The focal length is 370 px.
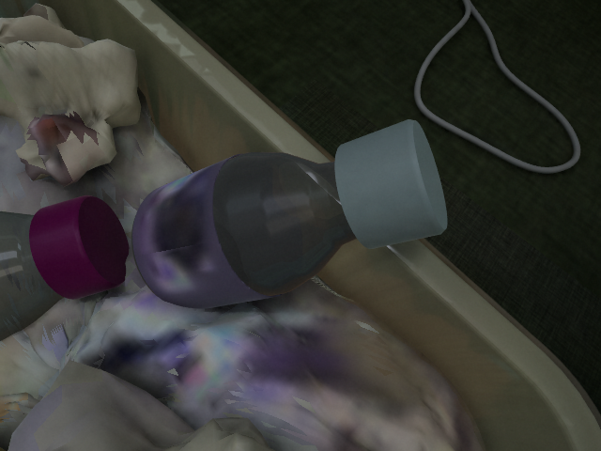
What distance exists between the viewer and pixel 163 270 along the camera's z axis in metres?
0.121

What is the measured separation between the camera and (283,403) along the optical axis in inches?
4.64

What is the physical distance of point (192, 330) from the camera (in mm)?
127

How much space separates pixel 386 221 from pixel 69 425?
8.9 cm

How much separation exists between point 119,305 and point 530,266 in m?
0.607

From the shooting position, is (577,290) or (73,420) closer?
(73,420)

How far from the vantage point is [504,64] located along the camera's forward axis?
0.747 m

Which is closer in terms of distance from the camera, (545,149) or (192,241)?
(192,241)

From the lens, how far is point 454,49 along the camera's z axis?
0.736 meters

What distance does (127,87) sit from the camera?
15.8 cm

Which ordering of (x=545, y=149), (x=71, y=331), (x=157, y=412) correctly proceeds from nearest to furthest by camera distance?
(x=157, y=412)
(x=71, y=331)
(x=545, y=149)

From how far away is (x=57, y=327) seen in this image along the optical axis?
0.435 feet

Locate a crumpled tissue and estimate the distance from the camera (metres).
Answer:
(54, 150), 0.137 metres

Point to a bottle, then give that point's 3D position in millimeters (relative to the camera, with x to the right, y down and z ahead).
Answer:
[240, 246], at (-17, 6, 107)

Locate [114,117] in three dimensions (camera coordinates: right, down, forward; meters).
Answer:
(-0.080, -0.046, 0.158)

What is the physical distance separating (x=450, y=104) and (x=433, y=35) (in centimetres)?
17.5

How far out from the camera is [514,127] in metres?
0.681

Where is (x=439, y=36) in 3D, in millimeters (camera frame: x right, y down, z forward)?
(278, -380, 744)

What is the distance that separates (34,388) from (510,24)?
998 millimetres
